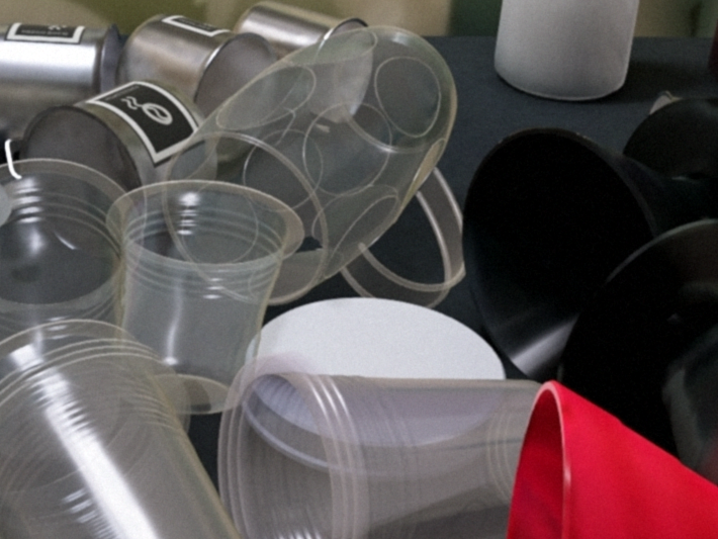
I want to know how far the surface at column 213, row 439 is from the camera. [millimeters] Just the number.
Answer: 441
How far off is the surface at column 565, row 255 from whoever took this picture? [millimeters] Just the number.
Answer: 503
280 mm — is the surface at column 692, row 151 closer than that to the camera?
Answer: no
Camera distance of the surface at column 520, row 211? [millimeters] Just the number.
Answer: 496
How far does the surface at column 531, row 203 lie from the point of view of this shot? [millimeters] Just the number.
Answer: 495
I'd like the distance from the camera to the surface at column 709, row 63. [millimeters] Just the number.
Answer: 745
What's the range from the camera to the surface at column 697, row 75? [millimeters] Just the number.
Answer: 741
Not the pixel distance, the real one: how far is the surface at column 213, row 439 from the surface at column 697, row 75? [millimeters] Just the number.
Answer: 402
